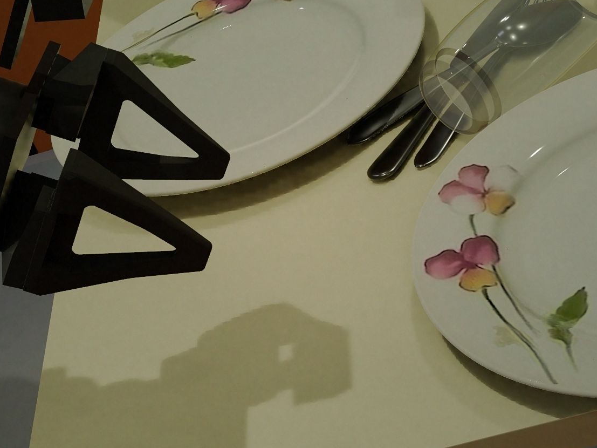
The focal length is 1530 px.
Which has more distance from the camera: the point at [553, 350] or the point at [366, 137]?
the point at [366, 137]
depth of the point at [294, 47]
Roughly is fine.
107 centimeters
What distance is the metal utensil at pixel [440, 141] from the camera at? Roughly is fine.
94 centimeters
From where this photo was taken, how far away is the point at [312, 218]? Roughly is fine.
93 centimeters
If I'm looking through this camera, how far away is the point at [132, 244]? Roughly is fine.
97 centimeters
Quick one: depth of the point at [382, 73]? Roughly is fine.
98 centimeters
